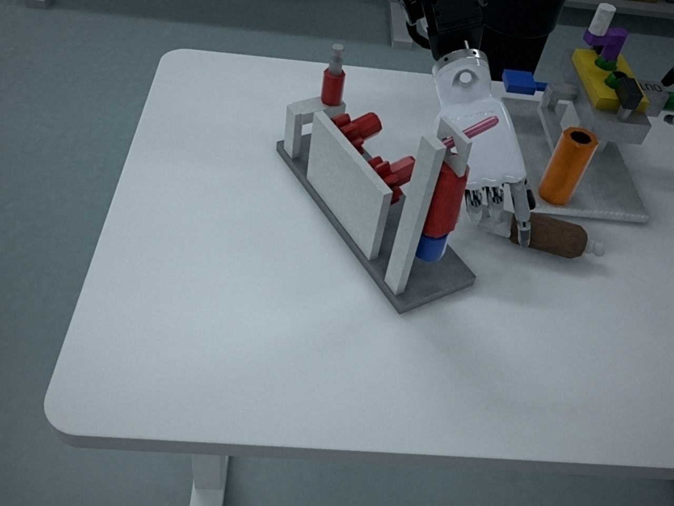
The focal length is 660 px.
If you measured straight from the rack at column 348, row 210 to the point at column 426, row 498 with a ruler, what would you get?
82.6 centimeters

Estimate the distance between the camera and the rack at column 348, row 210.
66.0 centimeters

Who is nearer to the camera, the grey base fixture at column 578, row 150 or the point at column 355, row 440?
the point at column 355, row 440

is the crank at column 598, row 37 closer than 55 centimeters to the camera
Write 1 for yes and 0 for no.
0

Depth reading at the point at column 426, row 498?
128.4 centimeters

